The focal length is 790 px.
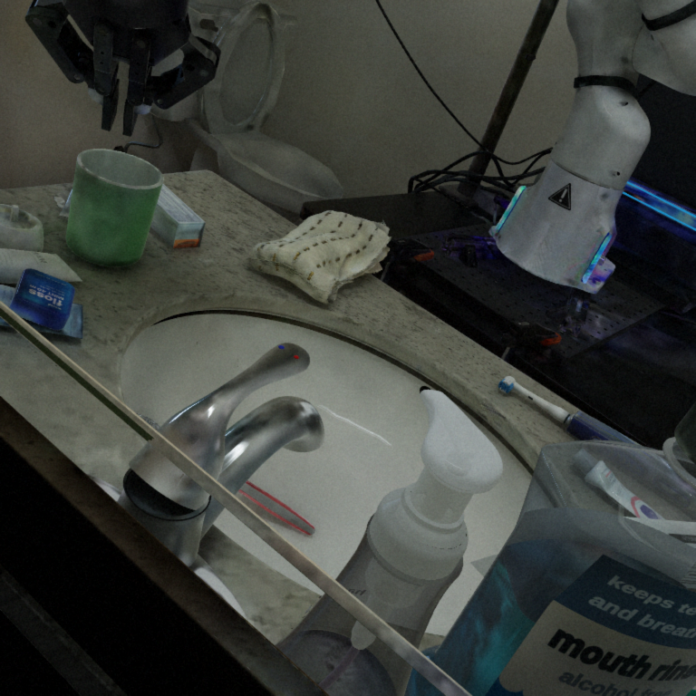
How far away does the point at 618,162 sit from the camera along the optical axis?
101.8 centimetres

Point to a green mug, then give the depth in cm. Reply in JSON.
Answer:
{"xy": [111, 236], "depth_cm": 70.3}

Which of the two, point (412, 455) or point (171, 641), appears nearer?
point (171, 641)

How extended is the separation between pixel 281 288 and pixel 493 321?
1.147ft

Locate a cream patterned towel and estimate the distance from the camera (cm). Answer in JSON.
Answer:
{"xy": [342, 251], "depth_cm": 84.6}

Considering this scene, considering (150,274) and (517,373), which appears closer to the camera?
(150,274)

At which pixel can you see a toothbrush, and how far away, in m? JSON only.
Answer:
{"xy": [275, 508], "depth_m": 0.712}

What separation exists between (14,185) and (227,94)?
708 millimetres

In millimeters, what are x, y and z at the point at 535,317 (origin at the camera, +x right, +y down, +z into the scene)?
(253, -41, 1068)

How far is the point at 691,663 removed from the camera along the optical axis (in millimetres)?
346

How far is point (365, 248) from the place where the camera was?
2.896 ft

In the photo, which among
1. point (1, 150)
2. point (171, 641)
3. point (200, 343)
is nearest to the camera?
point (171, 641)

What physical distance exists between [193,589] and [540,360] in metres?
0.71

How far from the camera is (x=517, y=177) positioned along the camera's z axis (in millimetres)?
1195

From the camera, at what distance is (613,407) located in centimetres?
95.2

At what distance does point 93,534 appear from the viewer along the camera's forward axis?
370 millimetres

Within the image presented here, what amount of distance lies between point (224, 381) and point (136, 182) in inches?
8.26

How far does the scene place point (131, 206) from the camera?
0.69m

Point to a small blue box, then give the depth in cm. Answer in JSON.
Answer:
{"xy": [51, 312], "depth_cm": 58.9}

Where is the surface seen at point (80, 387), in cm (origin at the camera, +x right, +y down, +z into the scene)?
(-19.5, 2.9, 57.3)

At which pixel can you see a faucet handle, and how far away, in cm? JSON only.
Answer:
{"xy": [195, 430], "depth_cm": 41.4}

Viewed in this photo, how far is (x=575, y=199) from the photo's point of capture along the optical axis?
104.5cm
